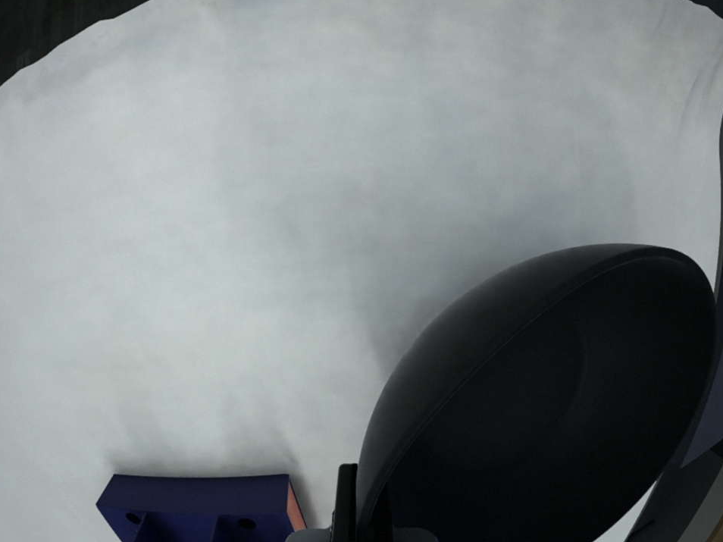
Input: Let me know whether the surface at (188, 346) is farther from the camera than 240 millimetres.
Output: no
Input: How far does the black bowl located at (523, 438) lie from the point of view of this shot? Give it in mm.
Output: 173
Input: What's the range from the camera to the surface at (287, 421)? Give it in mm.
Output: 177
